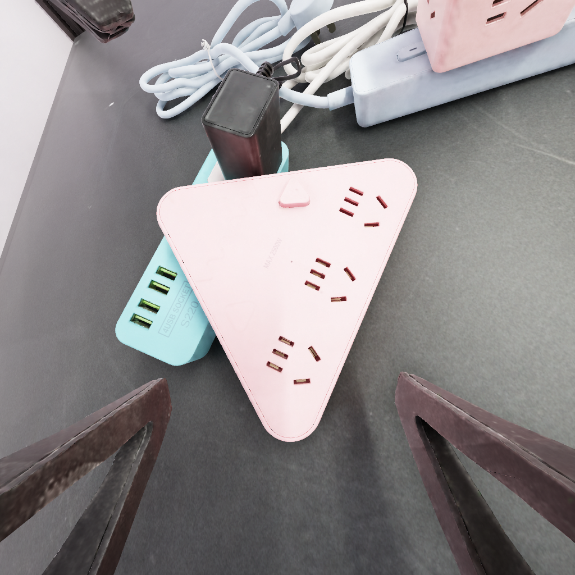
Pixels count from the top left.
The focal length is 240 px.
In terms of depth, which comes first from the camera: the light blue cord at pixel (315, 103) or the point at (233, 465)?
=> The point at (233, 465)
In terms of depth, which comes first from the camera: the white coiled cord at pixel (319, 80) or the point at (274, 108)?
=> The point at (274, 108)
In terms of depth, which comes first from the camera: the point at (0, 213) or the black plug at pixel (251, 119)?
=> The black plug at pixel (251, 119)
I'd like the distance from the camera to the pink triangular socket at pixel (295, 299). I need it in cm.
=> 11 centimeters
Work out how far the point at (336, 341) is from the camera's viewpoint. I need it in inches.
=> 4 inches
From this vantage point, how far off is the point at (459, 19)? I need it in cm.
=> 12 centimeters
